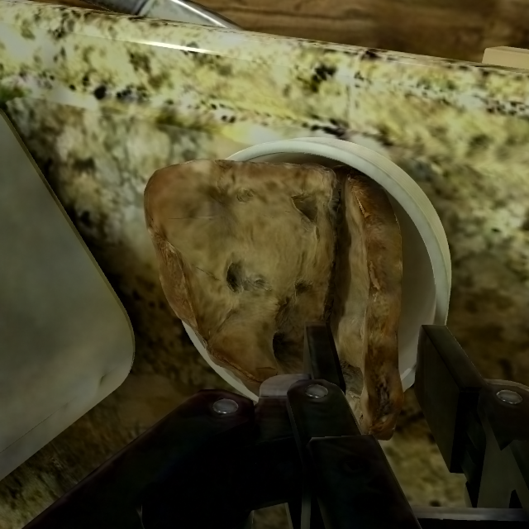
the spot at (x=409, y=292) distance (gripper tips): 9.0 cm.
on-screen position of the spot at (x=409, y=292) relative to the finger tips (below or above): Above.
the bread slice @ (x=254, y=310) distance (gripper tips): 4.6 cm.
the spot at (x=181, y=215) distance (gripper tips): 7.2 cm.
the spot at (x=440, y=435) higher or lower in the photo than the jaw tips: Lower.
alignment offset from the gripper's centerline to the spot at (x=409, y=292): 3.0 cm to the right, then 1.1 cm down.
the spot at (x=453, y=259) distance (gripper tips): 10.2 cm.
